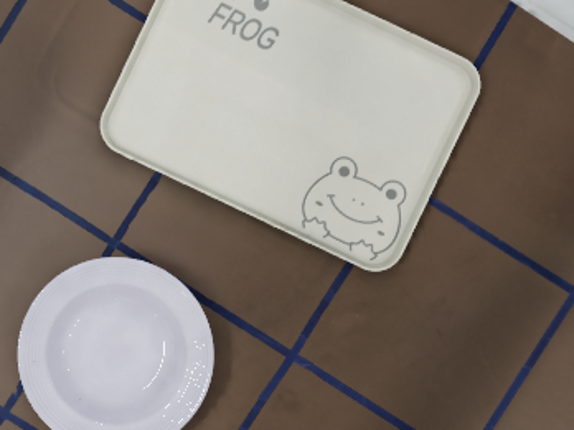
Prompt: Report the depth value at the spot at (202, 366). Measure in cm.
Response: Roughly 80.6 cm.

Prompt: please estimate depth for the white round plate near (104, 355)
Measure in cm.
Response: Roughly 82.6 cm.

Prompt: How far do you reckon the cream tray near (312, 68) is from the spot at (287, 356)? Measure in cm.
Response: Roughly 33.5 cm.

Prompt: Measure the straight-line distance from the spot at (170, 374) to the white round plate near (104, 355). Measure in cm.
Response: Roughly 8.1 cm.

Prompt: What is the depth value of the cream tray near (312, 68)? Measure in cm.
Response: Roughly 86.5 cm.

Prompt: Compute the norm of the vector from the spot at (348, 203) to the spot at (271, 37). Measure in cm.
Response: Roughly 21.2 cm.

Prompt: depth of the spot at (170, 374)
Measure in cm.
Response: Roughly 82.5 cm.

